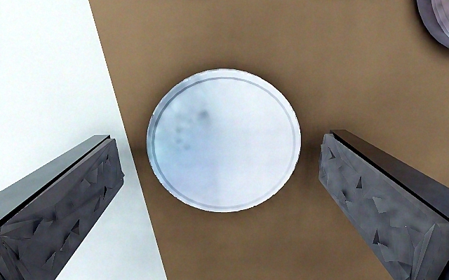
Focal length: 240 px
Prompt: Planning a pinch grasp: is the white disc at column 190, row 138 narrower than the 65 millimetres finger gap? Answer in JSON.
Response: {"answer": true}

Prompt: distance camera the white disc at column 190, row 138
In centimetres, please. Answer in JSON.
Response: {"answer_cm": 7.5}

